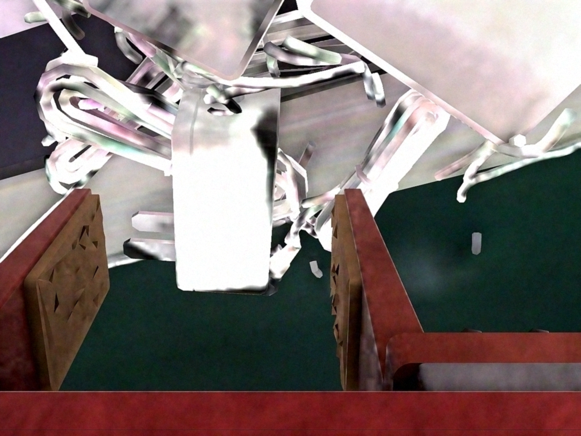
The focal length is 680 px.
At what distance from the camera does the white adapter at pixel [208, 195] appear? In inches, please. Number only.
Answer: 6.6
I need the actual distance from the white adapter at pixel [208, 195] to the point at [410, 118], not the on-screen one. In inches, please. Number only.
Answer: 2.1
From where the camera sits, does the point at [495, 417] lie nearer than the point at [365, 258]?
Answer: yes
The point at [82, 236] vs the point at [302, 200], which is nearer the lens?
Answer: point at [82, 236]
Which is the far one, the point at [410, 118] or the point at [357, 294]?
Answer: point at [410, 118]
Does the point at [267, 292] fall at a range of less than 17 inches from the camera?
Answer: yes
